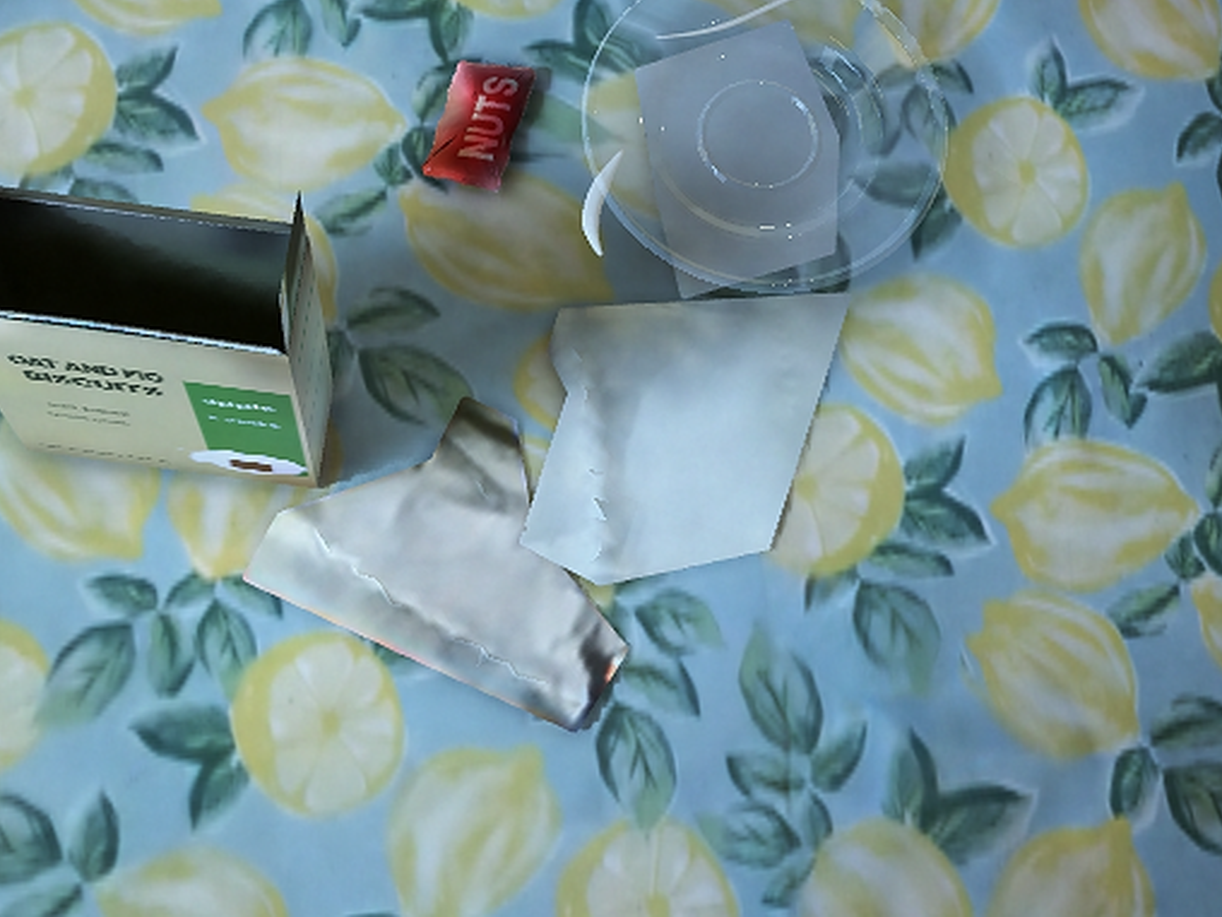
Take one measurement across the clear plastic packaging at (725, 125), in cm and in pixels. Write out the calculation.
Actual size ≈ 17.1 cm
Edge pixels: (582, 125), (947, 125)
Size in the image = 947 − 582 = 365 px
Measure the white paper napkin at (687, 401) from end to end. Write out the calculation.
Actual size ≈ 12.9 cm
Edge pixels: (662, 572), (703, 300)
Size in the image = √((703 − 662)² + (572 − 300)²) = 275 px
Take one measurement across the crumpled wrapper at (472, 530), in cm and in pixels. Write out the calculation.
Actual size ≈ 11.0 cm
Edge pixels: (413, 659), (517, 435)
Size in the image = √((517 − 413)² + (659 − 435)²) = 247 px
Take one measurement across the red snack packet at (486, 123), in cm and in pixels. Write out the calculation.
Actual size ≈ 3.3 cm
Edge pixels: (445, 110), (512, 132)
Size in the image = √((512 − 445)² + (132 − 110)²) = 71 px
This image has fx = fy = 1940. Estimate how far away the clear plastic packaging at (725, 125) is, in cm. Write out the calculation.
Depth = focal length × actual size ÷ size in the image = 1940 × 17.1 ÷ 365 = 90.9 cm
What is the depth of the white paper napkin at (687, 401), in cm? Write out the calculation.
Depth = focal length × actual size ÷ size in the image = 1940 × 12.9 ÷ 275 = 91.0 cm
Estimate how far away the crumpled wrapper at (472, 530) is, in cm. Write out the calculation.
Depth = focal length × actual size ÷ size in the image = 1940 × 11.0 ÷ 247 = 86.4 cm
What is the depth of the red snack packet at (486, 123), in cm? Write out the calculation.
Depth = focal length × actual size ÷ size in the image = 1940 × 3.3 ÷ 71 = 90.2 cm
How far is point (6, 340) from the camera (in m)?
0.73
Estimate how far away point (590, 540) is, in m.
0.85
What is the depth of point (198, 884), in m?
0.80
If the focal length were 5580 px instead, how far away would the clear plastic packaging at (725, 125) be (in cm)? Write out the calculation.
Depth = focal length × actual size ÷ size in the image = 5580 × 17.1 ÷ 365 = 261.4 cm
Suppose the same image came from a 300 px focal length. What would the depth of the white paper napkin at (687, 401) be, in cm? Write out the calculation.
Depth = focal length × actual size ÷ size in the image = 300 × 12.9 ÷ 275 = 14.1 cm
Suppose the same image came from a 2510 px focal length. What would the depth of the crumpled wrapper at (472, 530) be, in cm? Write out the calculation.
Depth = focal length × actual size ÷ size in the image = 2510 × 11.0 ÷ 247 = 111.8 cm
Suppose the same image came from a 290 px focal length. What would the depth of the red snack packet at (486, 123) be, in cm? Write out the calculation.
Depth = focal length × actual size ÷ size in the image = 290 × 3.3 ÷ 71 = 13.5 cm
